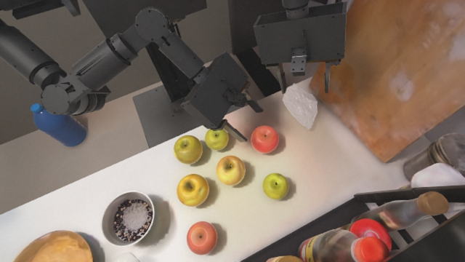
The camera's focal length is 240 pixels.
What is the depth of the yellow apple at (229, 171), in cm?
59.2
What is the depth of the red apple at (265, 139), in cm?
64.3
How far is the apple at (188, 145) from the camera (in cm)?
63.7
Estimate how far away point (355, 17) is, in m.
0.555
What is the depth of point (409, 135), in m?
0.544
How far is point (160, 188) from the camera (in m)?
0.639
